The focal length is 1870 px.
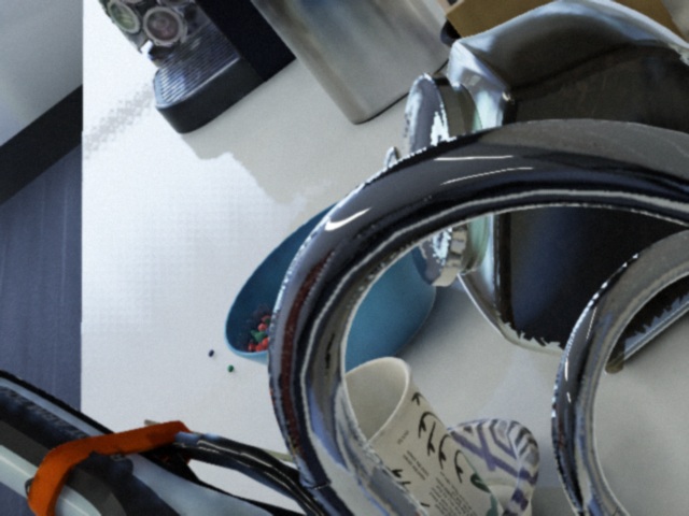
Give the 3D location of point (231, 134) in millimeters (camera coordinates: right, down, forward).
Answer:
(-116, -128, 1938)

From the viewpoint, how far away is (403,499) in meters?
0.66

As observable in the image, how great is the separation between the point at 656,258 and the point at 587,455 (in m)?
0.08

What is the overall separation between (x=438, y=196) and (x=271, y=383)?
0.345ft

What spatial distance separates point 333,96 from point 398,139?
104 mm

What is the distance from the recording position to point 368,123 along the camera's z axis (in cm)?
171.8

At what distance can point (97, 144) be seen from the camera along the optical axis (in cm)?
222.3

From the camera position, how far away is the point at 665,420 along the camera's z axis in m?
1.07

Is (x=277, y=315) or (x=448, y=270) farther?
(x=448, y=270)

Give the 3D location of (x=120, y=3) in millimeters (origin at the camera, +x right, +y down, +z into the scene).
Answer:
(-266, -302, 2220)

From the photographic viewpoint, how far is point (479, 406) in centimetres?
121.7

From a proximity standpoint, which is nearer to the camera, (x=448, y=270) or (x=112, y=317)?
(x=448, y=270)

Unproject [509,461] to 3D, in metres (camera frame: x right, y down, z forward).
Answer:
(0.098, 0.121, 1.111)

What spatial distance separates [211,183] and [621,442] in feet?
2.80

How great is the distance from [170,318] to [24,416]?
2.613ft

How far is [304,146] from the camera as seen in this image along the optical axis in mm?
1778

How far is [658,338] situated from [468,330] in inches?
7.50

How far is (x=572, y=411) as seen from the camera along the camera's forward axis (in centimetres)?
74.3

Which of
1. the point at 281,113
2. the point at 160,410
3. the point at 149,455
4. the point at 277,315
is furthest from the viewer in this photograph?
the point at 281,113

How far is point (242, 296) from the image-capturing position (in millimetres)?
1432

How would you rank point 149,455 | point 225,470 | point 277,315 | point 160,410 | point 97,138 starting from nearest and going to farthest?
1. point 277,315
2. point 149,455
3. point 225,470
4. point 160,410
5. point 97,138

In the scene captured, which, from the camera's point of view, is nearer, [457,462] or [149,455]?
[149,455]

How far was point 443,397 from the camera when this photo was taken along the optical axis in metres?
1.26
